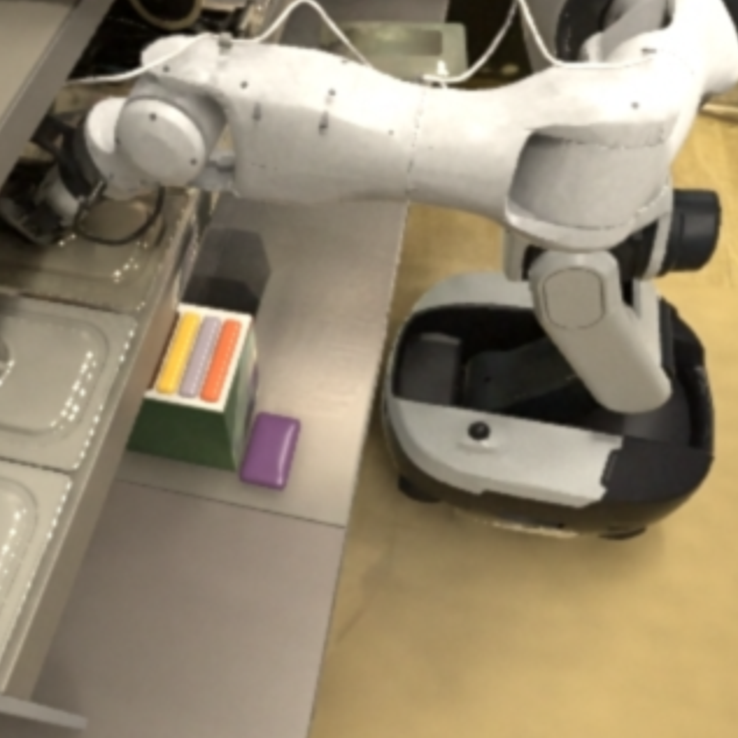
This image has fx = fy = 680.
For this image, determine the depth of pixel (131, 192).
A) 15.2 cm
B) 29.5 cm
C) 7.8 cm
D) 57.2 cm
D) 57.2 cm
Estimate the distance between the camera and pixel (129, 653).
A) 44.8 cm
B) 69.9 cm
B) 69.9 cm
From the camera, how far is pixel (443, 389)?
A) 1625.3 cm
B) 768.4 cm
C) 171.8 cm
D) 363.3 cm
C) 171.8 cm
